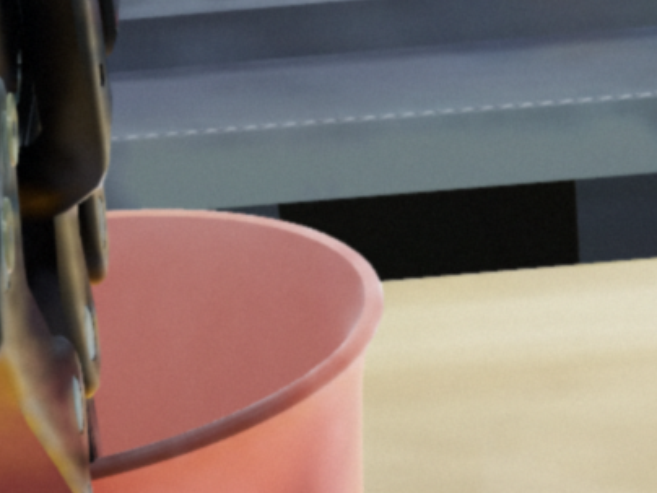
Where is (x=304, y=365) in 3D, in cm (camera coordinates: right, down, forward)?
(-0.3, 1.4, 35.8)

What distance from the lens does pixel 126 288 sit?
0.373 meters

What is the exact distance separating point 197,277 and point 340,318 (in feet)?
0.097

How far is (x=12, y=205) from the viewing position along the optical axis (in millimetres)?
226

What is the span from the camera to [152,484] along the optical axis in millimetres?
306

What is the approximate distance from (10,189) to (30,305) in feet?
0.042

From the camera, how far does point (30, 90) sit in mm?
267

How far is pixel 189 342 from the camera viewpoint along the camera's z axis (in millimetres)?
371

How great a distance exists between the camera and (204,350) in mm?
371

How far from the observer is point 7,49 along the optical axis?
0.253 metres

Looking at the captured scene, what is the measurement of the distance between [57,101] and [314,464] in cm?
7.8

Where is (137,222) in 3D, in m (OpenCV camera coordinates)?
(-0.023, -0.003, 0.373)

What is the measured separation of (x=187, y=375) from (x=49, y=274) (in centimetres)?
10.4

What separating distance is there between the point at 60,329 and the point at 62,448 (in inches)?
1.12

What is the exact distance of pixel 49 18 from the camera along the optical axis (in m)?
0.252

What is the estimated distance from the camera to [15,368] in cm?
22.0

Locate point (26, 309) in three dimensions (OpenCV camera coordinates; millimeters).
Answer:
(-23, 5, 230)
